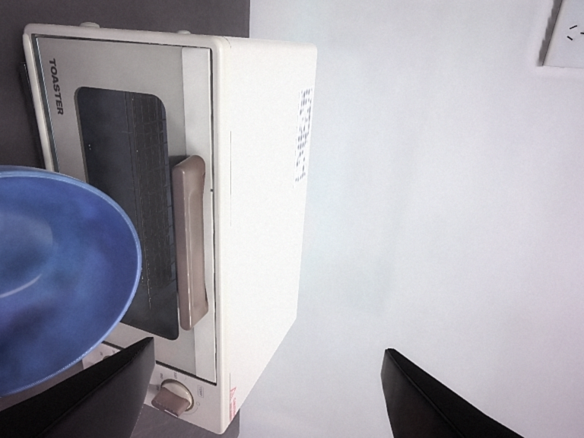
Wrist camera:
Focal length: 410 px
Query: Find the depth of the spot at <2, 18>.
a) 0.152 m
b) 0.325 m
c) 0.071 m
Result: b
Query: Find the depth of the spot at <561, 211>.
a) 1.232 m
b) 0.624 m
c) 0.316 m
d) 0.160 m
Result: b
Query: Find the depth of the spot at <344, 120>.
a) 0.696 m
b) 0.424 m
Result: a
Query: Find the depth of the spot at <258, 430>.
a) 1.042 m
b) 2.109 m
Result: a
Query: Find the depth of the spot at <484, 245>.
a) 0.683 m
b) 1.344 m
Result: a
